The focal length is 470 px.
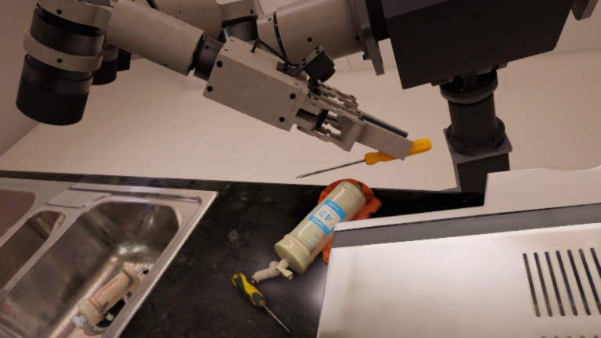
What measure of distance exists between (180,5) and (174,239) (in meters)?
0.458

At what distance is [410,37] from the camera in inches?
30.38

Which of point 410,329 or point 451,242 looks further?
point 451,242

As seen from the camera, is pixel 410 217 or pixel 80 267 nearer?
pixel 410 217

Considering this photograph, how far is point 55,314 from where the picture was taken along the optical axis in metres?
1.091

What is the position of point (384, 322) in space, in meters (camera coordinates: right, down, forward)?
(0.065, 0.119, 0.368)

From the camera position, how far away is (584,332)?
314 millimetres

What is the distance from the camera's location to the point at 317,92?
0.427m

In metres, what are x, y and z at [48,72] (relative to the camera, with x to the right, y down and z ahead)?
(-0.217, -0.083, 0.408)

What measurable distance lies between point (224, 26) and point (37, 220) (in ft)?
2.513

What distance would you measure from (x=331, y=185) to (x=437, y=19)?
34.3 centimetres

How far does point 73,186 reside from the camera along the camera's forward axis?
1.253 m

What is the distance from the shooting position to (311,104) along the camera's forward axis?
1.341ft

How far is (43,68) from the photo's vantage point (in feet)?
1.333

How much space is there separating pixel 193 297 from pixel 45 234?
657 millimetres

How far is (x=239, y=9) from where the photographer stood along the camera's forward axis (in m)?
0.844

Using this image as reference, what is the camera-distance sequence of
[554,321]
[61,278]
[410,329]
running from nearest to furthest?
1. [554,321]
2. [410,329]
3. [61,278]
